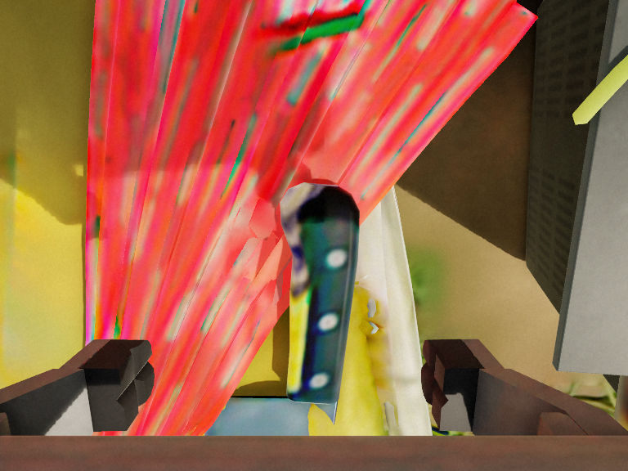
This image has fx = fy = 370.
Q1. Estimate the camera's range to the yellowish chive scrap near (614, 80).
A1. The range from the camera to the yellowish chive scrap near (614, 80) is 6.7in.

Q2. Looking at this photo, what's the depth of the spot at (72, 428)?
A2. The estimated depth of the spot at (72, 428) from the camera is 3.4in.

Q3. Camera-to-steel cleaver near (322, 298) range?
A3. In this image, the depth of the steel cleaver near (322, 298) is roughly 6.5in.

